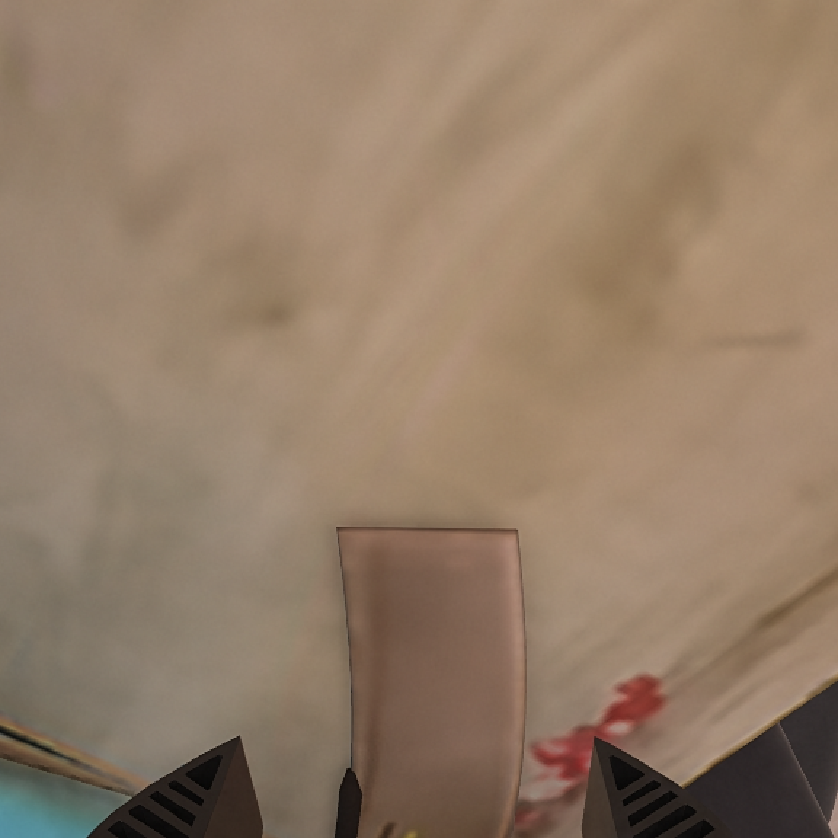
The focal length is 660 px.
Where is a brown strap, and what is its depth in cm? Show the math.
Position in the image: (424, 651)
Edge pixels: (350, 682), (526, 683)
Size in pixels = √((526 - 350)² + (683 - 682)²) = 176 px
True size ≈ 4.0 cm
Distance = focal length × true size / size in pixels = 660 × 4.0 / 176 = 15.0 cm
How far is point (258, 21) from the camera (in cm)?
9.1
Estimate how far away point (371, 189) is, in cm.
10.1
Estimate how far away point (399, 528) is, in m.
0.130
